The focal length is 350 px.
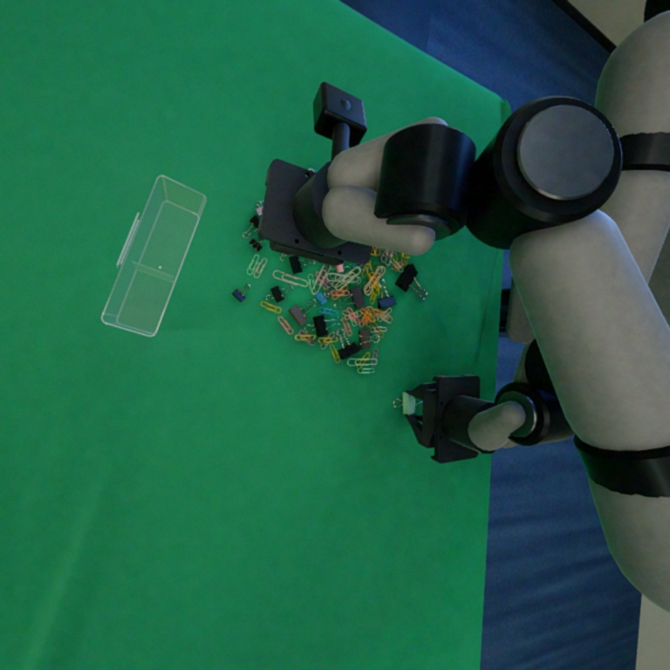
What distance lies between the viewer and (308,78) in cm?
45.2

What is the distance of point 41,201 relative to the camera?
0.340 m

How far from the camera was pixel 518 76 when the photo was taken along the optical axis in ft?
5.549

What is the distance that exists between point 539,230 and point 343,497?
420 millimetres

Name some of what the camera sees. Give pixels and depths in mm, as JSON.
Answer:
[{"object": "clear plastic organizer", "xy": [160, 260], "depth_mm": 382}]

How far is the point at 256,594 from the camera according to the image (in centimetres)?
43.3

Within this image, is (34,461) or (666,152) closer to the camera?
(666,152)

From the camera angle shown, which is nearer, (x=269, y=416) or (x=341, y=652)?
(x=269, y=416)

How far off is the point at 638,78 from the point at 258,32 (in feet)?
1.324

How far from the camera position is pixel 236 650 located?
0.424 meters

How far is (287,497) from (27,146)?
18.46 inches

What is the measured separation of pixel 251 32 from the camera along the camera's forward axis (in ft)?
1.381

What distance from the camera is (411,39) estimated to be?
56.18 inches

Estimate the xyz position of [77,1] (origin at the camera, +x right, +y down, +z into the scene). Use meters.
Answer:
(-0.258, -0.335, 0.349)

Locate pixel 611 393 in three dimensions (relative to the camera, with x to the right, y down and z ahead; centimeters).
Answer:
(13.7, 2.9, 17.3)

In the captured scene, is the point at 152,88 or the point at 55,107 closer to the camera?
the point at 55,107

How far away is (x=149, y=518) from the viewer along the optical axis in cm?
38.3

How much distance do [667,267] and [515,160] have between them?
41.2 centimetres
